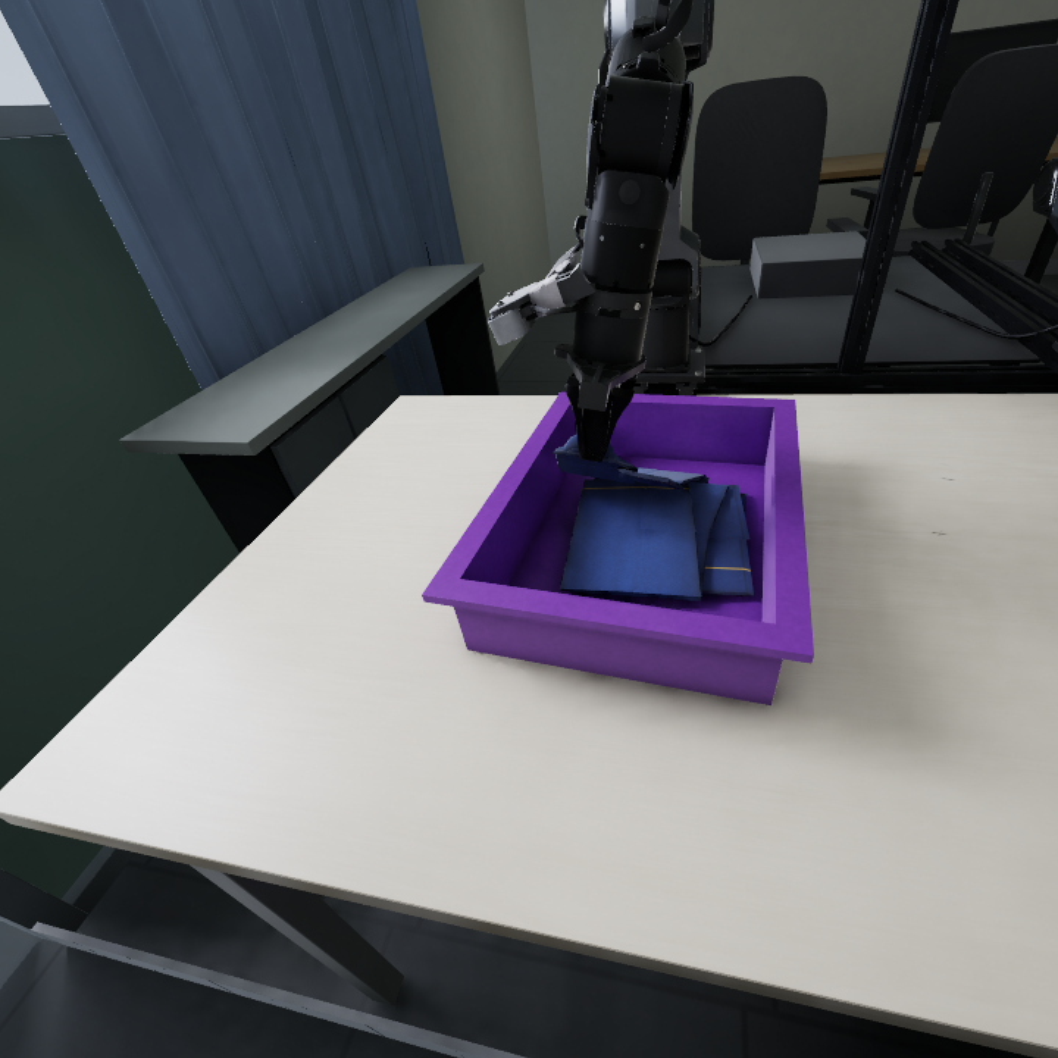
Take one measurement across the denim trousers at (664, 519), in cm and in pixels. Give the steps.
Actual span ≈ 16.8 cm
Opposite edges: (577, 514), (746, 525)
Span in the image = √((746 − 577)² + (525 − 514)²) = 169 px
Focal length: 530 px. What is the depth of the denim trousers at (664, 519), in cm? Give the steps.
Depth = focal length × actual span / span in the image = 530 × 16.8 / 169 = 52.7 cm
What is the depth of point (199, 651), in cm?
48.9
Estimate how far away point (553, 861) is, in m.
0.324
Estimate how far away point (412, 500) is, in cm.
65.3
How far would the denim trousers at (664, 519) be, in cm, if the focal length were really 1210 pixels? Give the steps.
Depth = focal length × actual span / span in the image = 1210 × 16.8 / 169 = 120.3 cm
